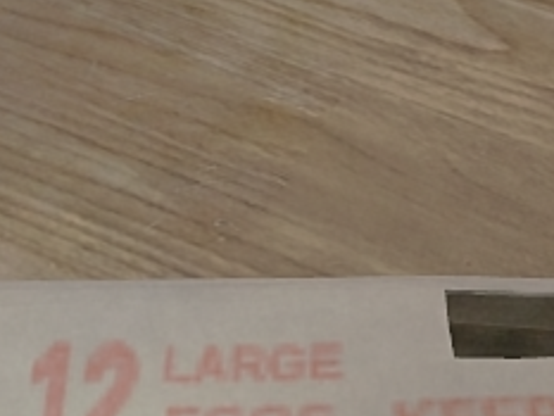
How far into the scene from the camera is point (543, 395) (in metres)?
0.097

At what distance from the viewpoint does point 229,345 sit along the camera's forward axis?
4.19 inches

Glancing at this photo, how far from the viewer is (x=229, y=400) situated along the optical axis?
0.335ft

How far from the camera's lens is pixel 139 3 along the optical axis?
33.8cm

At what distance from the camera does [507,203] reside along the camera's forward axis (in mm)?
277

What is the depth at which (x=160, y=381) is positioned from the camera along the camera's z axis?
0.105 m

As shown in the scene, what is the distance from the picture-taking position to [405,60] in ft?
1.027
